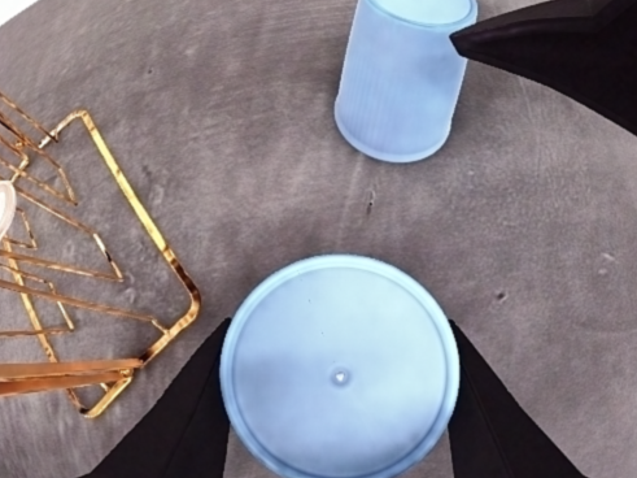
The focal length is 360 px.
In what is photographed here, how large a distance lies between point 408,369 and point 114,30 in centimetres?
40.7

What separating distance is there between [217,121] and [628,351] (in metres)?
0.35

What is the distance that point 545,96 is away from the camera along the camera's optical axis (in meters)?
0.25

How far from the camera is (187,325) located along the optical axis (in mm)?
211

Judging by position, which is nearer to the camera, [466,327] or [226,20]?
[466,327]

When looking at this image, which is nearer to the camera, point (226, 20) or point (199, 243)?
point (199, 243)

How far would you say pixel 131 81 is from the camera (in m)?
0.27

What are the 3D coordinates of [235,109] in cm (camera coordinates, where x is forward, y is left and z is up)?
(25.3, 6.1, 9.6)

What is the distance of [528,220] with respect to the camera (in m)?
0.22

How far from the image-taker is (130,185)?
243mm

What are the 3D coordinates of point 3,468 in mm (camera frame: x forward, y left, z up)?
(187, 285, -187)

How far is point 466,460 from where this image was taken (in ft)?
0.24

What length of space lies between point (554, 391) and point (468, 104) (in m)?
0.21

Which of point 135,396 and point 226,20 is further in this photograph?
point 226,20

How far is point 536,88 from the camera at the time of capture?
0.25 m

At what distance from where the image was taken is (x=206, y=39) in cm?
27.8

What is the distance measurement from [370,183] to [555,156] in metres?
0.15
